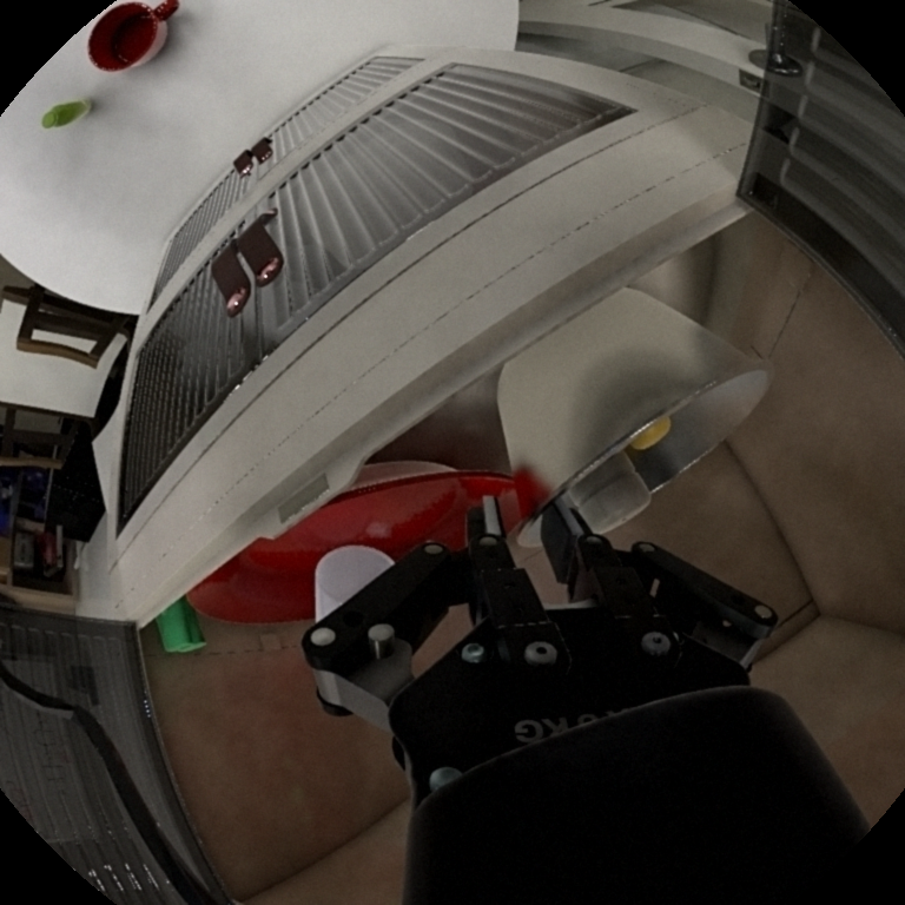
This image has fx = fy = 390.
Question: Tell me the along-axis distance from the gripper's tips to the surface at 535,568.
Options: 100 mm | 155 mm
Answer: 155 mm

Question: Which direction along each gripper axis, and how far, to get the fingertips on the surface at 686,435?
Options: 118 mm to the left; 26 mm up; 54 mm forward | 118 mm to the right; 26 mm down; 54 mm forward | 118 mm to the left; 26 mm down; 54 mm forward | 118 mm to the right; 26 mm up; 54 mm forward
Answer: 118 mm to the right; 26 mm up; 54 mm forward

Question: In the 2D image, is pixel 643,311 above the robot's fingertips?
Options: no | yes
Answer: yes

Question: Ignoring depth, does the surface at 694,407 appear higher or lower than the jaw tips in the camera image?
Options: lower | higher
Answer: higher

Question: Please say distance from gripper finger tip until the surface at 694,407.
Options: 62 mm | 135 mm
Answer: 135 mm

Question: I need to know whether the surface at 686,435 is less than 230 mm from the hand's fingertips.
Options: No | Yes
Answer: Yes

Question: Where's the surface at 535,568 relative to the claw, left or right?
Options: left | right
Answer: right

